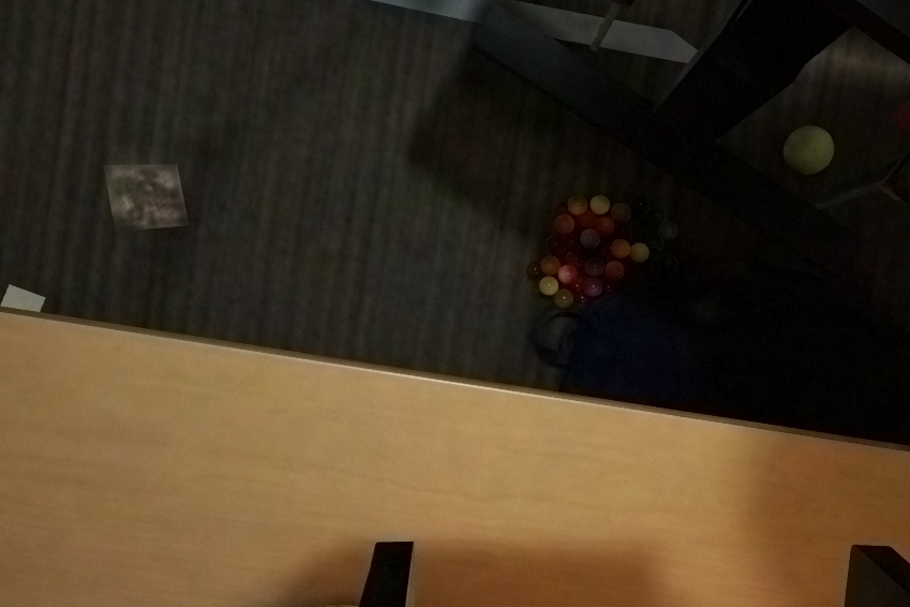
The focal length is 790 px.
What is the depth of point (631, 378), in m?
1.024
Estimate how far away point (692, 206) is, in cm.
115.2
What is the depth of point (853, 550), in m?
0.154
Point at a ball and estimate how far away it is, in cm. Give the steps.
Location: (812, 157)
Edges: (783, 150), (833, 150)
Span in the image = 833 − 783 = 50 px
Physical span ≈ 6.6 cm
Distance = focal length × physical span / span in the image = 790 × 6.6 / 50 = 104.3 cm
